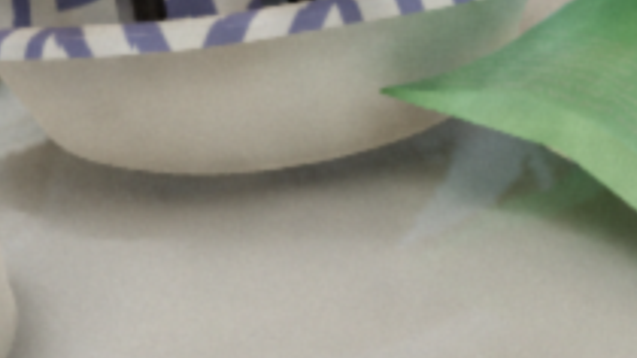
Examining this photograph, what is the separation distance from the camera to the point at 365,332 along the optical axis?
0.669 ft

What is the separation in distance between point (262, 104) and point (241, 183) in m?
0.02

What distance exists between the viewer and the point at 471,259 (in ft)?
0.73

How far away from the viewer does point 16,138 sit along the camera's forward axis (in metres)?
0.32

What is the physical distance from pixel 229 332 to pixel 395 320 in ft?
0.08

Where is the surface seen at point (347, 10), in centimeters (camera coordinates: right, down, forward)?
(0.5, -2.9, 23.5)

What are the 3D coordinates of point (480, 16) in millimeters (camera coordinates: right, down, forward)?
(32, -32, 265)

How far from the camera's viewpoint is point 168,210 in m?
0.26

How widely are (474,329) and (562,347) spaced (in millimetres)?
15

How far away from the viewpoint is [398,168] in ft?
0.87

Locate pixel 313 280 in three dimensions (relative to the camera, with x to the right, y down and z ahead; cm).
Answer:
(-0.1, 1.6, 22.4)

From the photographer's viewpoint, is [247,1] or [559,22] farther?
[247,1]

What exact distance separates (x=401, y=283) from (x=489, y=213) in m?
0.03

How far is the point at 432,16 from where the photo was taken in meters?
0.25

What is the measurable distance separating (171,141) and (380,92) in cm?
4.2

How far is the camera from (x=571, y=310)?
200mm

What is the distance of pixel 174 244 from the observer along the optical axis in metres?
0.25

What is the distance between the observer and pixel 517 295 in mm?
207

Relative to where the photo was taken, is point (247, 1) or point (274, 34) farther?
point (247, 1)

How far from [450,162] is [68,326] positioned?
8.2cm
